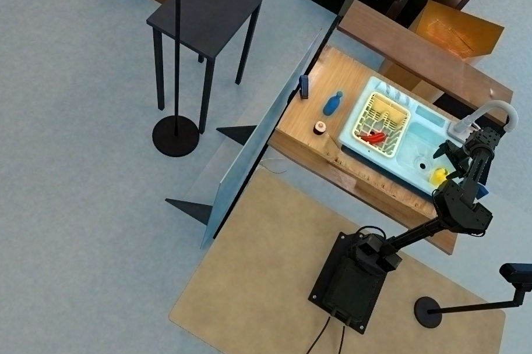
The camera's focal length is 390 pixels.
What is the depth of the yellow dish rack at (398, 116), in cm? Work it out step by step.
Physical size ≈ 13.4 cm
Edge pixels: (360, 113), (402, 135)
Size in the image = √((402 - 360)² + (135 - 113)²) = 47 px
Depth = focal length × physical size / size in the image = 390 × 13.4 / 47 = 111.2 cm
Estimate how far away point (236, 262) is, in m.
0.979
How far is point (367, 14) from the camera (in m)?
1.308
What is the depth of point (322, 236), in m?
1.054
